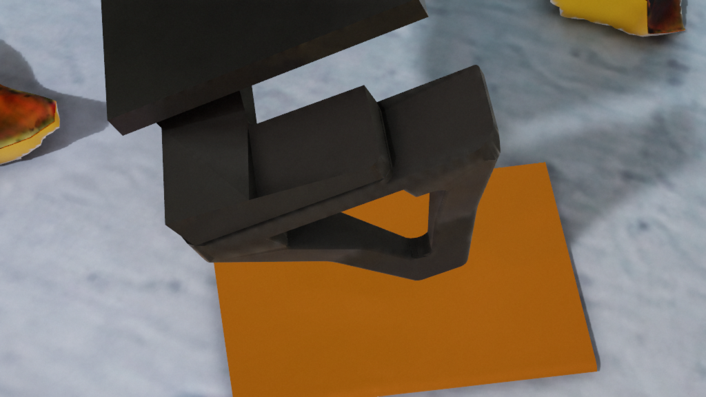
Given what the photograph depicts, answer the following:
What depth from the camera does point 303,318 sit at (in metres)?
0.396

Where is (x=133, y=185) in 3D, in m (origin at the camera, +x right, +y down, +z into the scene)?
(-0.069, -0.004, 0.432)

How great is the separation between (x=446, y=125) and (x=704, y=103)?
0.660 feet

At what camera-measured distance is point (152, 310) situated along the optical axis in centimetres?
40.5

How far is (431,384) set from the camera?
0.382 m

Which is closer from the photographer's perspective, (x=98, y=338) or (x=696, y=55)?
(x=98, y=338)

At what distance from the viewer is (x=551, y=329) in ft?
1.288

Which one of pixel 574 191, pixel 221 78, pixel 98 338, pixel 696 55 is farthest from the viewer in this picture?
pixel 696 55

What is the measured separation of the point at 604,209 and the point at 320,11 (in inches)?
7.37

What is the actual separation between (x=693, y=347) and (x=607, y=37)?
0.121 metres

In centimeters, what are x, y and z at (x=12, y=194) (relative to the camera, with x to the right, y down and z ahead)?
(-10.6, -0.1, 43.1)

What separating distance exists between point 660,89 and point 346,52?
104 millimetres

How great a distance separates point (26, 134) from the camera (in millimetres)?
423

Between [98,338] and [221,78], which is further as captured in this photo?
[98,338]

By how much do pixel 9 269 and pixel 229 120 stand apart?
0.517 feet

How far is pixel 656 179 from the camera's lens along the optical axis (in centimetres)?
42.8

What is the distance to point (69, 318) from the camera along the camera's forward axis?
40.3cm

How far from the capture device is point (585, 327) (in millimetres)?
393

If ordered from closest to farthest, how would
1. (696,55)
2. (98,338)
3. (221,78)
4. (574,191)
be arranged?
(221,78) → (98,338) → (574,191) → (696,55)

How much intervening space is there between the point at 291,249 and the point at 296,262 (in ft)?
0.371

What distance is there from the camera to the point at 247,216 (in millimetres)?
273

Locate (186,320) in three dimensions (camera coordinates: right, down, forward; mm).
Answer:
(-49, 36, 402)

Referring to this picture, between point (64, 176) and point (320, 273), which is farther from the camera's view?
point (64, 176)
